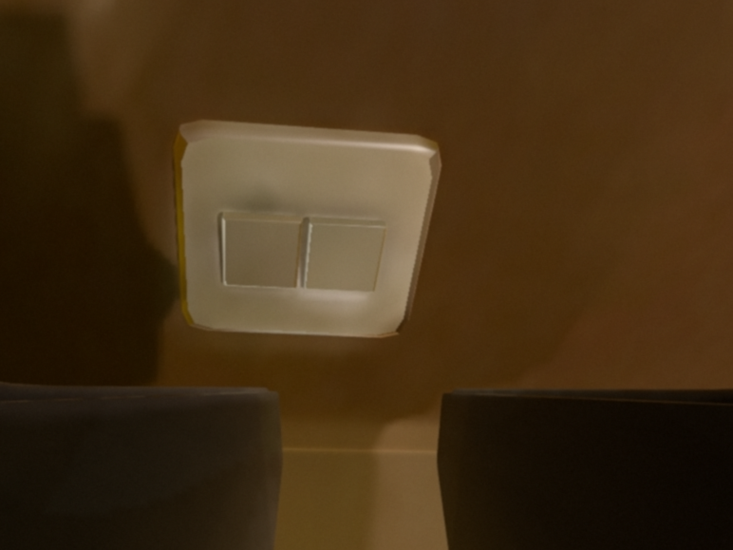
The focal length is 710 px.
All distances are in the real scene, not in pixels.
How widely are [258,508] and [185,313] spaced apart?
7.92 inches

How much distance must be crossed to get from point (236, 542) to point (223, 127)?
17.5 centimetres

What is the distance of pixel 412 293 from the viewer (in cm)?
26.2

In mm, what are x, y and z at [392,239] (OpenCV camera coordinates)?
(9, -12, 245)

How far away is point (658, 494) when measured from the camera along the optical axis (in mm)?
29

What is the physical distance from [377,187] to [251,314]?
2.79 inches

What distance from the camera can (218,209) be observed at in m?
0.232

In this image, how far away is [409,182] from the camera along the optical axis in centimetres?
23.0

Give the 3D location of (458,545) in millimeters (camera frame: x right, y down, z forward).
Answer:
(9, 27, 73)

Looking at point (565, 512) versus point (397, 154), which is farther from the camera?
point (397, 154)

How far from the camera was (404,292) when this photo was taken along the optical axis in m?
0.260

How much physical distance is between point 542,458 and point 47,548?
0.029 metres

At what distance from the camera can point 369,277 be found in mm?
249

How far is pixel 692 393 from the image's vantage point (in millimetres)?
29

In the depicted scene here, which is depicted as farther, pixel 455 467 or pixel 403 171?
pixel 403 171

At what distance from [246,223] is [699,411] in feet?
0.686

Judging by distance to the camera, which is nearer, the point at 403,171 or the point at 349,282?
the point at 403,171

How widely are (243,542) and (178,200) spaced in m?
0.182

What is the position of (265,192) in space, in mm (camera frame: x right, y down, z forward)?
(-33, -27, 229)

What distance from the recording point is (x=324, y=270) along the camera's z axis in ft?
0.803

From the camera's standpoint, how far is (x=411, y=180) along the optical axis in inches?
9.05

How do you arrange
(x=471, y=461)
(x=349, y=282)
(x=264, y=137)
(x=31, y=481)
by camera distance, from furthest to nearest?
(x=349, y=282)
(x=264, y=137)
(x=471, y=461)
(x=31, y=481)

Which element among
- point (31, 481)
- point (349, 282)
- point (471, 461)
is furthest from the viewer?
point (349, 282)
